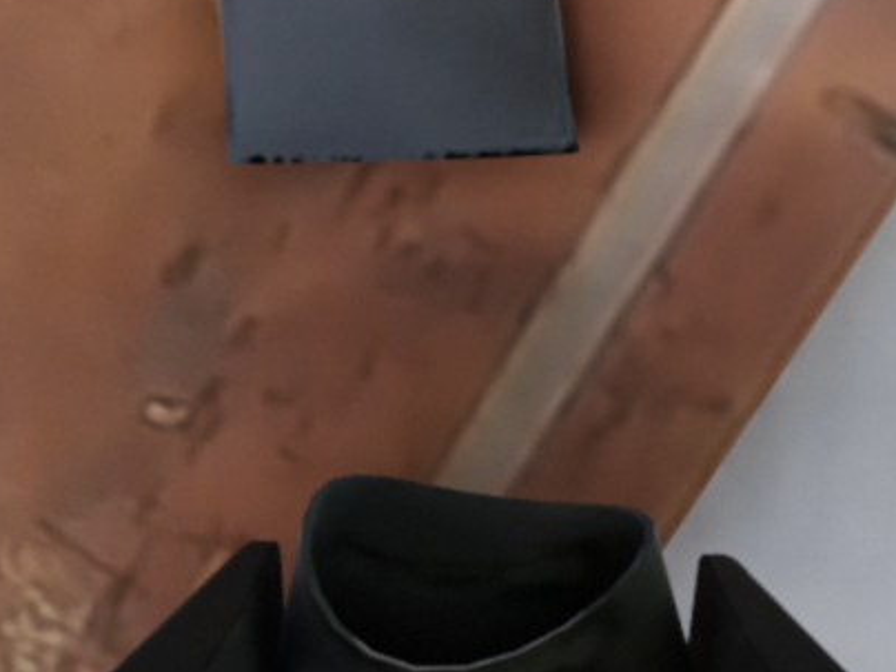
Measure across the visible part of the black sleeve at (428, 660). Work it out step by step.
Physical size ≈ 3.7 cm
Edge pixels: (275, 657), (691, 666)
Size in the image = √((691 - 275)² + (666 - 657)²) = 416 px
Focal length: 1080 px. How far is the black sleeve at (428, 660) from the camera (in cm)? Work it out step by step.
Distance = focal length · physical size / size in the image = 1080 · 3.7 / 416 = 9.6 cm
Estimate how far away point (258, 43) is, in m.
0.117
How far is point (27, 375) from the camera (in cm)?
14.3
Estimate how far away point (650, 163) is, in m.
0.134
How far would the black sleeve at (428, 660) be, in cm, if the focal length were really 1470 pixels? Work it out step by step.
Distance = focal length · physical size / size in the image = 1470 · 3.7 / 416 = 13.1 cm
